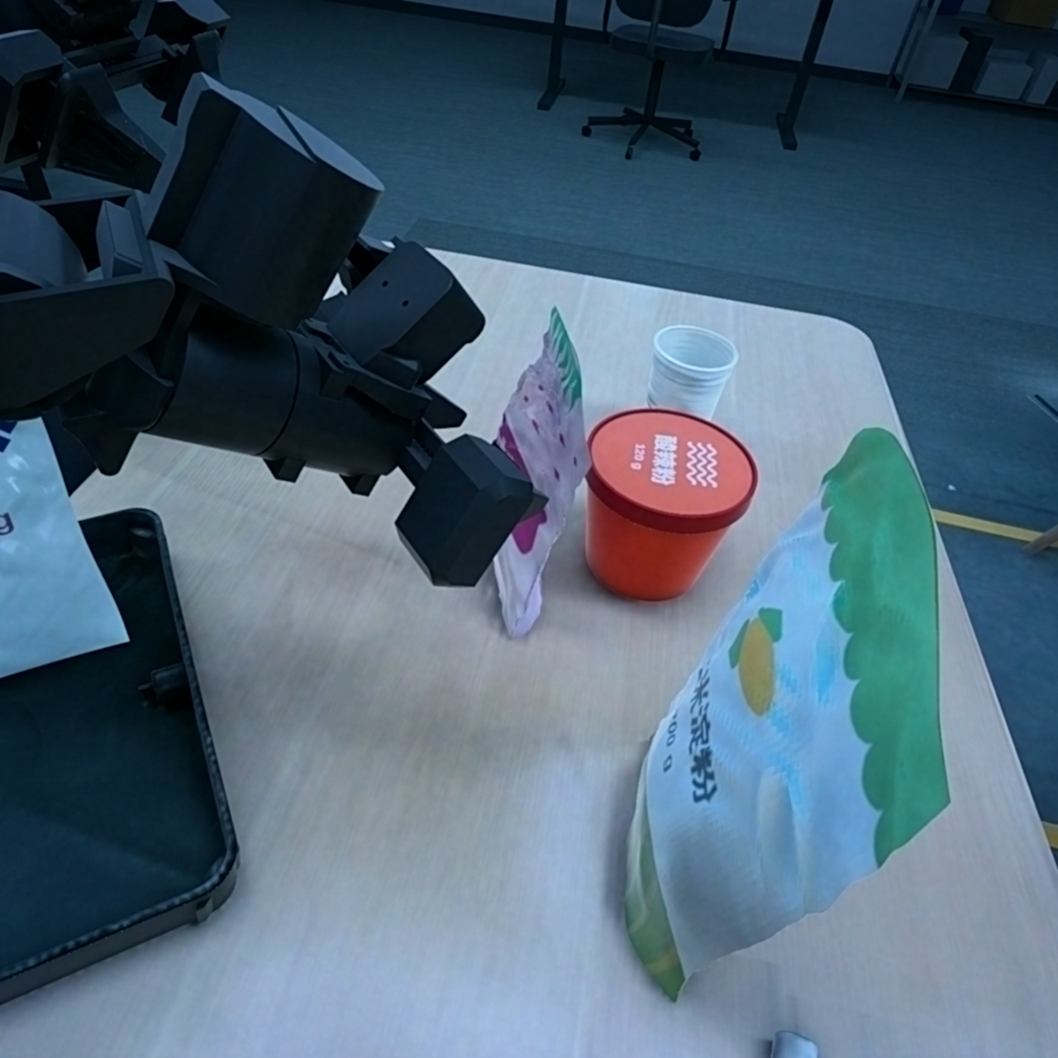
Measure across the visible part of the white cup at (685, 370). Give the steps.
Physical size ≈ 6.4 cm
Edge pixels: (652, 363), (727, 379)
Size in the image = √((727 − 652)² + (379 − 363)²) = 77 px
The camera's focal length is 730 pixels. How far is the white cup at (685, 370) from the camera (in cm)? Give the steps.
Distance from the camera = focal length × physical size / size in the image = 730 × 6.4 / 77 = 60.7 cm
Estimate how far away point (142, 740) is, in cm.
41.6
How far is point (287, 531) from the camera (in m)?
0.55
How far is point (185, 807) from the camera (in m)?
0.39
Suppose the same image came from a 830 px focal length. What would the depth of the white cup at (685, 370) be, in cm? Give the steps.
Distance from the camera = focal length × physical size / size in the image = 830 × 6.4 / 77 = 69.0 cm
